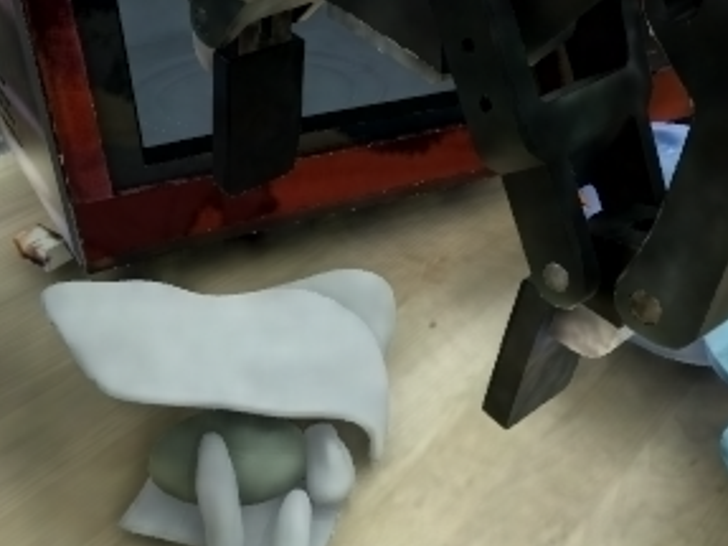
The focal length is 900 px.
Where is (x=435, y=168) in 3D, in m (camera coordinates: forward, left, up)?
(0.600, -0.046, 0.068)

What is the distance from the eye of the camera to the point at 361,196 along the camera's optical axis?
583 millimetres

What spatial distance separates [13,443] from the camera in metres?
0.450

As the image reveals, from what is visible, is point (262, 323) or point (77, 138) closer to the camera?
point (262, 323)

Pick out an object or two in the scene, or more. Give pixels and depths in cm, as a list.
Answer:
- light grey cloth (199, 488): 37.8 cm

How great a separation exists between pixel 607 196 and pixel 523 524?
0.276 m

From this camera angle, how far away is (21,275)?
581 millimetres

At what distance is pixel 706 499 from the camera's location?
42.0 cm

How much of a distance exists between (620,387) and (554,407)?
0.042 metres

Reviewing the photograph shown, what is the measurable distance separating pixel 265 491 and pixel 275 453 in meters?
0.018

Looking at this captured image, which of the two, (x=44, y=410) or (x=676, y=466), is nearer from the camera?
(x=676, y=466)

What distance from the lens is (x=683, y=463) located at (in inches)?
17.30

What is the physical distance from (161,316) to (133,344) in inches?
1.09

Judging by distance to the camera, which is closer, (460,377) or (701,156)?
(701,156)

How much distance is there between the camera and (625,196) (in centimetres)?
16.1

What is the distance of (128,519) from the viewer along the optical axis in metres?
0.397

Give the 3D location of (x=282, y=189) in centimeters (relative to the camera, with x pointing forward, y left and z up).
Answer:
(55.2, 5.0, 5.0)

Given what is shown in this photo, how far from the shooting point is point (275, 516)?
0.398 m
